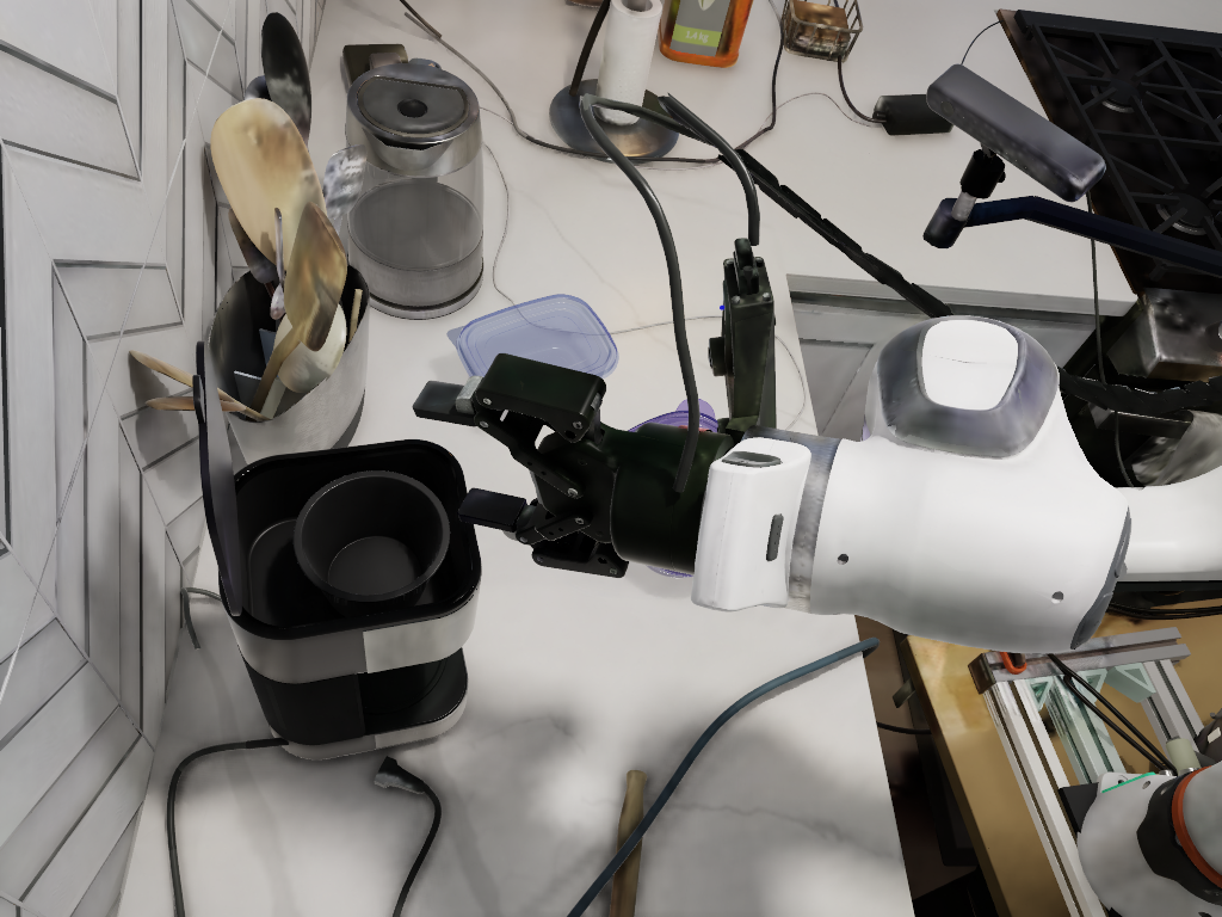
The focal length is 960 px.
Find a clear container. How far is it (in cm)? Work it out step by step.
Position in the image: (427, 191)
Opposite edges: (412, 58), (418, 306)
Apparent size = √((418 − 412)² + (306 − 58)²) = 248 px
True size ≈ 25.5 cm
Depth = focal length × true size ÷ apparent size = 960 × 25.5 ÷ 248 = 98.7 cm
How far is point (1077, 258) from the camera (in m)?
1.356
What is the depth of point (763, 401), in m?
0.505
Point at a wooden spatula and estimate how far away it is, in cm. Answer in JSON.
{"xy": [313, 320], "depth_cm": 78.6}
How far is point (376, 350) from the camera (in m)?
1.063
